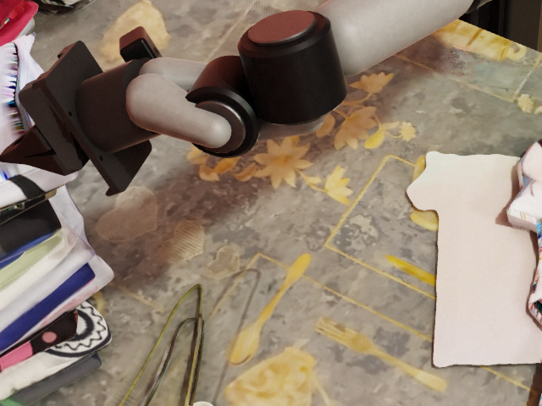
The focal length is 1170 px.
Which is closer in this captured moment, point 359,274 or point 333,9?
point 333,9

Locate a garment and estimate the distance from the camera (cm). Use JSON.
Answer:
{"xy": [25, 205], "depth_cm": 92.2}

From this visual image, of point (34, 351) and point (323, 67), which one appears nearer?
point (323, 67)

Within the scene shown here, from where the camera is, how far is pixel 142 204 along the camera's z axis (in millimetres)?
1156

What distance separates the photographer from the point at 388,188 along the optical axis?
1.132 metres

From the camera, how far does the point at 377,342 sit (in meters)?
1.040

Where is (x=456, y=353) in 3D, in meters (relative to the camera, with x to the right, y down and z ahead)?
(0.161, 0.131, 1.016)

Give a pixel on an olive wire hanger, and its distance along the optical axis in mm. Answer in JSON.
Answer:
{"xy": [200, 312], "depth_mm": 1066}

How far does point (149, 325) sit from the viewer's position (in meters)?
1.078

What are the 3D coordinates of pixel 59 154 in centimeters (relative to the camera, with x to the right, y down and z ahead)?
(-15.3, -3.5, 84.8)

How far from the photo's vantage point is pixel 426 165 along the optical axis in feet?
3.745

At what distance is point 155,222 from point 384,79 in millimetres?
280

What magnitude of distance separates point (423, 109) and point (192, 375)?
1.198 ft

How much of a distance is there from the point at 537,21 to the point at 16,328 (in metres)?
0.953

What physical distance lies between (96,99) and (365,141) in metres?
0.404

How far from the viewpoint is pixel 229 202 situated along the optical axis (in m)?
1.145

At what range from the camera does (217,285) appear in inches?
43.04

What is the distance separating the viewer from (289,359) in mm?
1041

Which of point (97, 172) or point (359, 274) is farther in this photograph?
point (97, 172)
